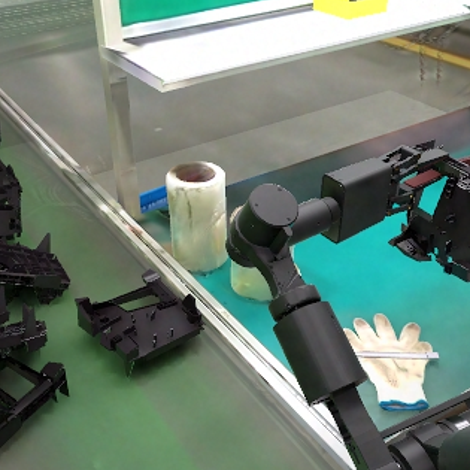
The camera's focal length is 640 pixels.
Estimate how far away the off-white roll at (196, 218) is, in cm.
128.6
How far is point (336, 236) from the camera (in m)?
0.882
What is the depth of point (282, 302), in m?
0.712
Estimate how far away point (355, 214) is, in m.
0.875
